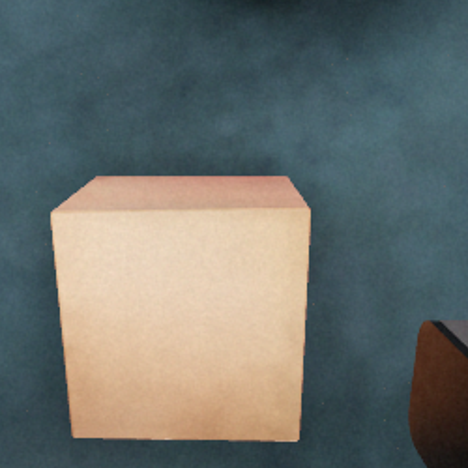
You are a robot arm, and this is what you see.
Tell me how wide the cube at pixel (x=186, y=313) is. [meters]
0.050
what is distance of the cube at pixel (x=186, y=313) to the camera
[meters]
0.127
